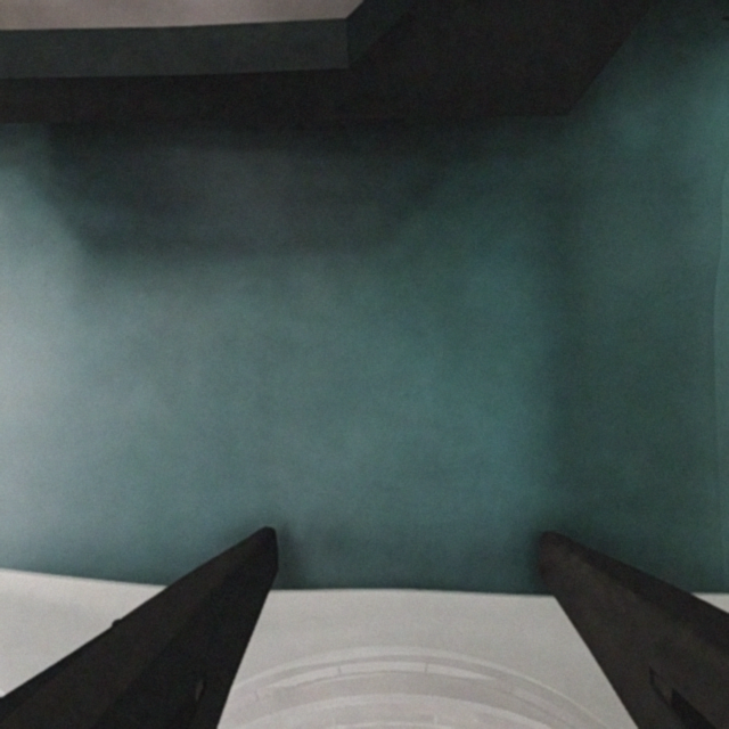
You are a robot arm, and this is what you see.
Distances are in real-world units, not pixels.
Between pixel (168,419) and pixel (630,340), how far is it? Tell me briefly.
Approximately 132 millimeters.
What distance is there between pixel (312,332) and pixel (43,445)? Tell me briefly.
82 millimeters or so.
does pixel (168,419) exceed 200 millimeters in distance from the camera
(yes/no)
No
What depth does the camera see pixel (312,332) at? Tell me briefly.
72 millimeters, roughly.
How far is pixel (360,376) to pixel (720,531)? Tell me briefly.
Straight line: 106 millimeters.
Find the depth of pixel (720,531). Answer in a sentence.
That's 69 millimeters.
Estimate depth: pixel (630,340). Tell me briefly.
Depth: 72 millimeters.
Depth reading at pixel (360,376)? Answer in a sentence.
I'd estimate 72 millimeters.
